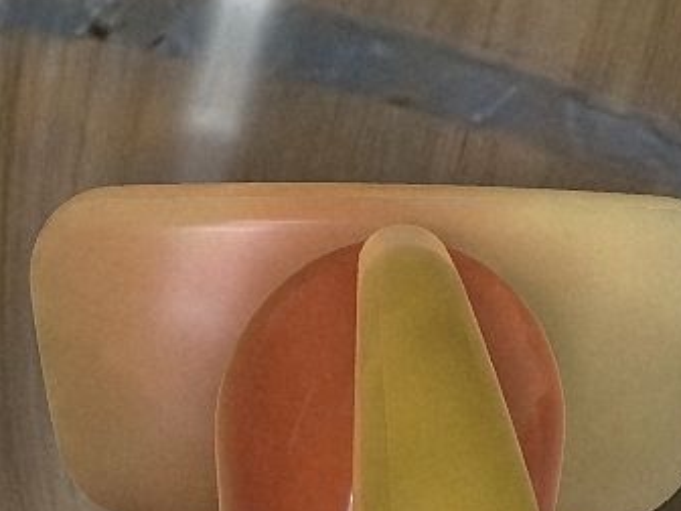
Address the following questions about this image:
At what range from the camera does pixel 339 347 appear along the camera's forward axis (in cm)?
6.3

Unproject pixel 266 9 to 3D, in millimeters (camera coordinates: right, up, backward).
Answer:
(-18, 61, -131)

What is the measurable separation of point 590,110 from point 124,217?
0.390 feet

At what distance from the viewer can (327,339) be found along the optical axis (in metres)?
0.064

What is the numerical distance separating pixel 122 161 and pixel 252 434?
10.5cm

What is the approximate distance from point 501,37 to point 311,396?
10.8cm

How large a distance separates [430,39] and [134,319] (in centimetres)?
9.8

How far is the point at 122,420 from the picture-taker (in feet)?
0.260

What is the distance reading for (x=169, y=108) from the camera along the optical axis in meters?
0.141

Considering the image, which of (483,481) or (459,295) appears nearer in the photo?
(483,481)

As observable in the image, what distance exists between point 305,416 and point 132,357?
0.099 ft

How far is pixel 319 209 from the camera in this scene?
73 mm

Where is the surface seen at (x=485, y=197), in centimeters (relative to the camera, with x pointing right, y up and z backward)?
(1.9, 0.8, -7.3)

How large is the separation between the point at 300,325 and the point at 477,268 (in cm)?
2.3

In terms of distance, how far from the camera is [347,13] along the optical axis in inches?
5.15

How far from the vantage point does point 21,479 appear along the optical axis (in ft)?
0.633

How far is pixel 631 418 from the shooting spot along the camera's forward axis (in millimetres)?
77

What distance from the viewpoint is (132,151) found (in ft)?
0.475

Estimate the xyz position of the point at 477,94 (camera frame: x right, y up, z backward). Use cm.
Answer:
(3.4, 4.1, -13.7)
